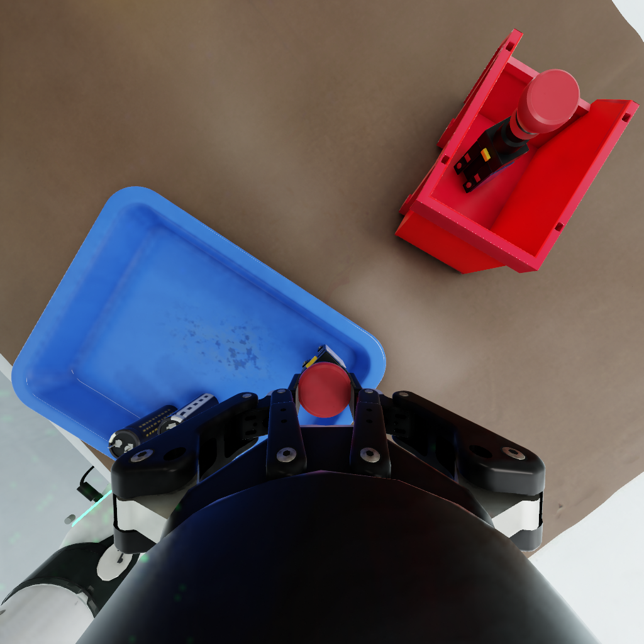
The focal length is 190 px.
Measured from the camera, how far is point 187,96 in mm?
214

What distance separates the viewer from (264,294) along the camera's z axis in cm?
21.9

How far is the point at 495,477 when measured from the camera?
0.056 metres

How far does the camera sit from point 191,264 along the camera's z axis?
0.719 ft

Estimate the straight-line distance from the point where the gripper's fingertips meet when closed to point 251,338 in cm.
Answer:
11.3

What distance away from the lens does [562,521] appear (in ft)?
0.779

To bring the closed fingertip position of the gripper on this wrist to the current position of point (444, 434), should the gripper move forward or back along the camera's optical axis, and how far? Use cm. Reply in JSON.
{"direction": "back", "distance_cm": 7.9}

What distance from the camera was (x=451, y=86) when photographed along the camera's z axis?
0.212 metres

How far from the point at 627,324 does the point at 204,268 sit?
512mm

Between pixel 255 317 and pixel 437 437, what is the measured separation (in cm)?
19.9

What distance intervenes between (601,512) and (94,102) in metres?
0.795

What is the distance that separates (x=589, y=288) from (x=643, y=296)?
0.066 meters

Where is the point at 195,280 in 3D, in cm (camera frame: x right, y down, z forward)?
(-15.0, -4.9, 22.0)

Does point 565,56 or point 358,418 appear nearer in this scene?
point 358,418

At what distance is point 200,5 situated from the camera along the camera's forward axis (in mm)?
209

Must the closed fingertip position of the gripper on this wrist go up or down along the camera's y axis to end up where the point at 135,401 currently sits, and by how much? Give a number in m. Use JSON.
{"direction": "down", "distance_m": 0.044}

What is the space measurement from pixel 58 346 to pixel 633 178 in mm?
678

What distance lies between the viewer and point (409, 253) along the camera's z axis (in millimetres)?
221

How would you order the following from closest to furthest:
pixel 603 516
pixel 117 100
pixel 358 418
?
1. pixel 358 418
2. pixel 117 100
3. pixel 603 516

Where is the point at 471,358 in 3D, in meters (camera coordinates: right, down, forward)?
(0.182, 0.045, 0.227)

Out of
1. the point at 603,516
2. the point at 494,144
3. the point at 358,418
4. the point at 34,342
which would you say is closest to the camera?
the point at 358,418

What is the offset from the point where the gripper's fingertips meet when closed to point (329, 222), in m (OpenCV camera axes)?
(0.007, -0.170, 0.063)

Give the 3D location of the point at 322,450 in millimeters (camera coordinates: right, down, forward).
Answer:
(0, 46, 67)

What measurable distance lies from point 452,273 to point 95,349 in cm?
43.8

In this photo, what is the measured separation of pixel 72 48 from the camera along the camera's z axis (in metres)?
0.212

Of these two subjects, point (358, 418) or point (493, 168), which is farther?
point (493, 168)

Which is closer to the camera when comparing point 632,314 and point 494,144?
point 494,144
